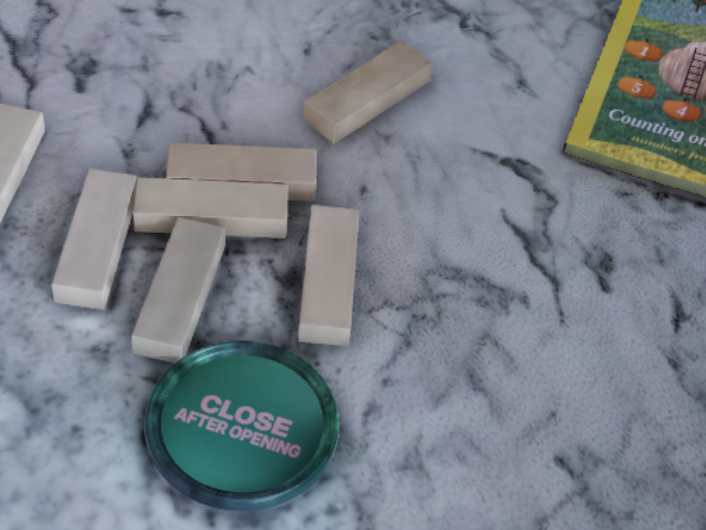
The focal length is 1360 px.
the green round lid at (271, 435) - width (cm) = 8.6
the wooden block at (335, 240) width (cm) = 2.4
3D distance between the green round lid at (271, 435) and the wooden block at (335, 240) (cm) = 11.1
the wooden block at (335, 240) camera depth (cm) = 66.8
